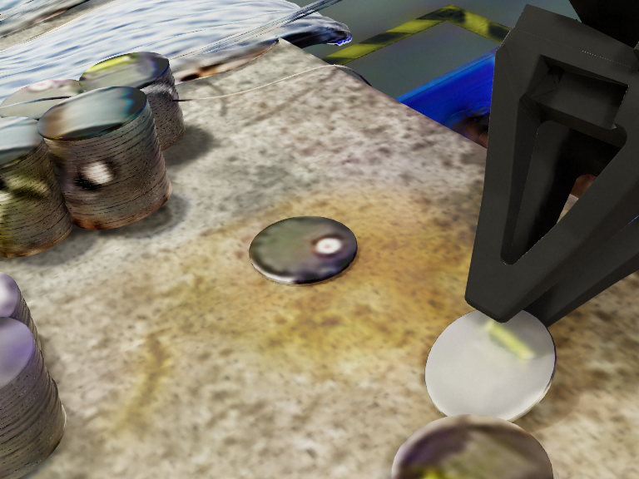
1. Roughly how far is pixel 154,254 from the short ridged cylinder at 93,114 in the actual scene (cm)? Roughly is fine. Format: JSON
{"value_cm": 6}
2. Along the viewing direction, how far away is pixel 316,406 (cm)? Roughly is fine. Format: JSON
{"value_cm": 29}
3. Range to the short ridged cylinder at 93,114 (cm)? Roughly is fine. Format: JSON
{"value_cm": 37}
